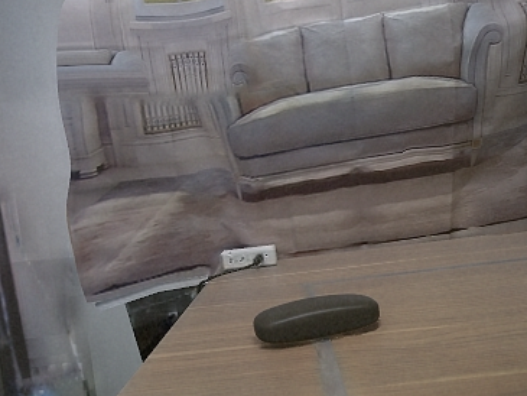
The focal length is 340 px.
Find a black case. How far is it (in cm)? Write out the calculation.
Position in the image: (364, 311)
Endpoints: (254, 329), (378, 305)
Apparent span = √((378 − 254)² + (329 − 305)²) = 126 px
True span ≈ 15.7 cm
Distance from the camera = focal length × true span ÷ apparent span = 340 × 15.7 ÷ 126 = 42.4 cm
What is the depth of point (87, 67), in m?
0.78
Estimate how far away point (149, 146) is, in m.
0.83
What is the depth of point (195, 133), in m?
0.86
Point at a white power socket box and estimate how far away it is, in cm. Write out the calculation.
Position in the image: (225, 263)
Endpoints: (219, 261), (275, 255)
Apparent span = √((275 − 219)² + (261 − 255)²) = 56 px
True span ≈ 14.1 cm
Distance from the camera = focal length × true span ÷ apparent span = 340 × 14.1 ÷ 56 = 85.6 cm
